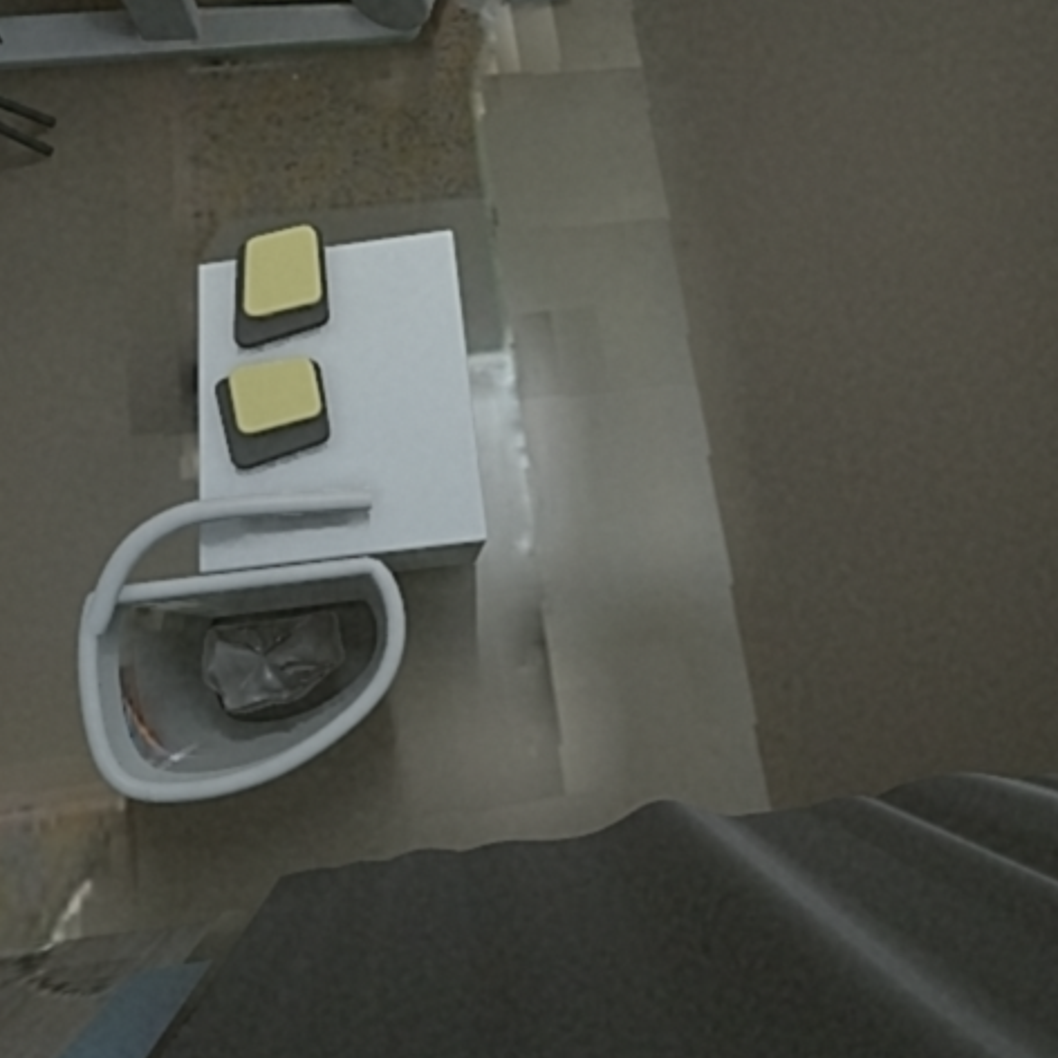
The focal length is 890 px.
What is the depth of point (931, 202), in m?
1.378
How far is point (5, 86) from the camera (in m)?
1.264
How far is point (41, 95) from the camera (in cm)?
126.6
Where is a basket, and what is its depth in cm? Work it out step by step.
Location: (124, 680)
Edge pixels: (78, 670), (405, 615)
Size in pixels = √((405 - 78)² + (670 - 615)²) = 332 px
True size ≈ 28.9 cm
Distance from the camera = focal length · true size / size in pixels = 890 · 28.9 / 332 = 77.5 cm
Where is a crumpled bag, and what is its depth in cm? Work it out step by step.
Location: (274, 662)
Edge pixels: (201, 673), (345, 653)
Size in pixels = √((345 - 201)² + (673 - 653)²) = 145 px
True size ≈ 15.4 cm
Distance from the camera = focal length · true size / size in pixels = 890 · 15.4 / 145 = 94.5 cm
